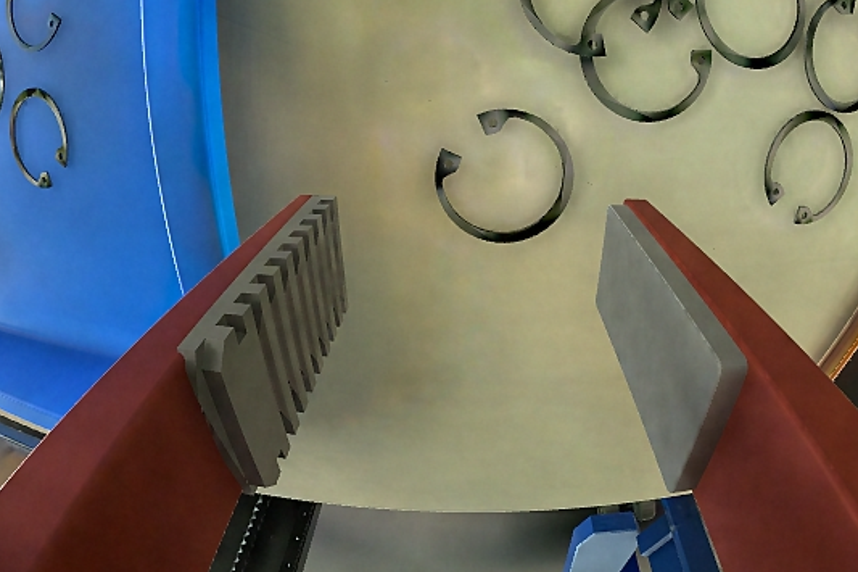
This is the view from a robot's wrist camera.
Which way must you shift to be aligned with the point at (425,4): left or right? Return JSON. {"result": "left"}
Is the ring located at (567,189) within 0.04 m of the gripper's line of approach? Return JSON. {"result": true}
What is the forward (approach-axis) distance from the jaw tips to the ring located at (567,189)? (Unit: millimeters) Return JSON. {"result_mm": 46}
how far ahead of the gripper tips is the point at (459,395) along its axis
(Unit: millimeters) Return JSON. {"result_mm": 48}
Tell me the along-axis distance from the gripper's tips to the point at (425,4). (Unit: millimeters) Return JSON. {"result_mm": 48}
